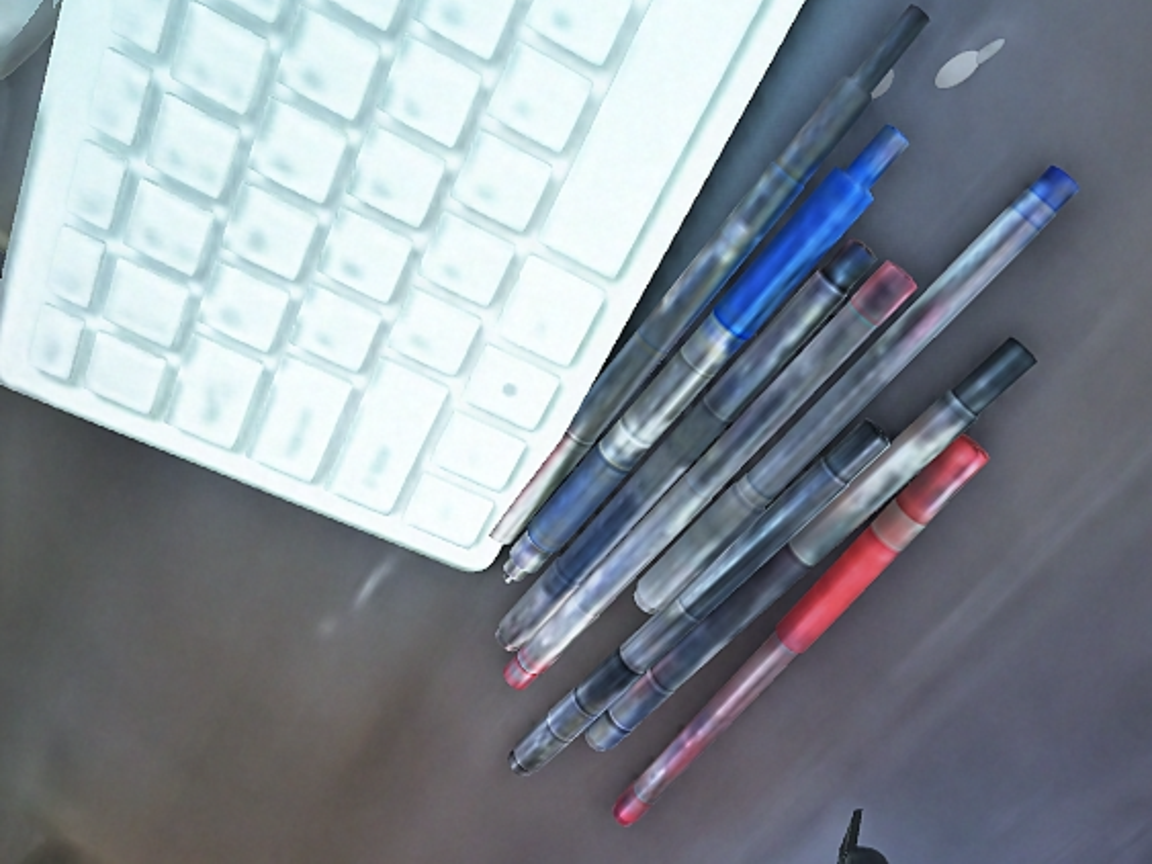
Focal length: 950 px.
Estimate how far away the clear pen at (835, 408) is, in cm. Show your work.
True size ≈ 13.9 cm
Opposite edges: (640, 606), (1067, 175)
Size in the image = √((1067 − 640)² + (606 − 175)²) = 607 px
Distance from the camera = focal length × true size ÷ size in the image = 950 × 13.9 ÷ 607 = 21.8 cm
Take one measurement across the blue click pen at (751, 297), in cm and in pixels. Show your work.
True size ≈ 14.2 cm
Opposite edges: (503, 575), (900, 132)
Size in the image = √((900 − 503)² + (575 − 132)²) = 595 px
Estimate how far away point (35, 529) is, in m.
0.265
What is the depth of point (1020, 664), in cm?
24.5
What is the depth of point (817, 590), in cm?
23.6
